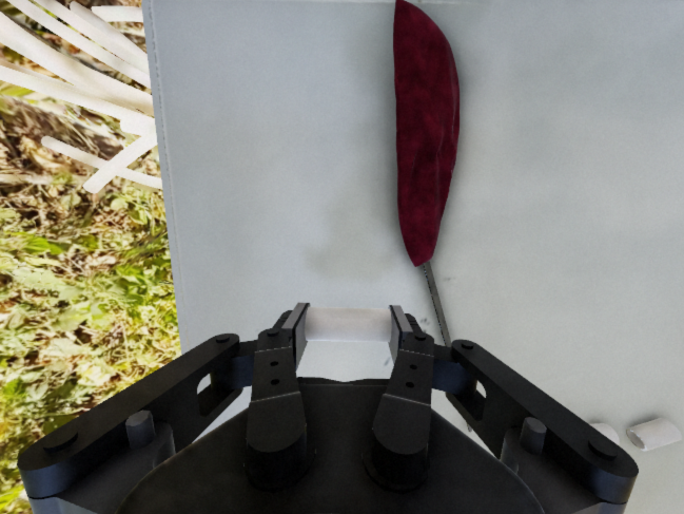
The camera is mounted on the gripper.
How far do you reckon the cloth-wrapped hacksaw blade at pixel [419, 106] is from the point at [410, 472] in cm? 18
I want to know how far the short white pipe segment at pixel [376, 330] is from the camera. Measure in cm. 14
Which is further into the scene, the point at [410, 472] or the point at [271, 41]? point at [271, 41]
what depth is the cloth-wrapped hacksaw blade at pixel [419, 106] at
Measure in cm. 16
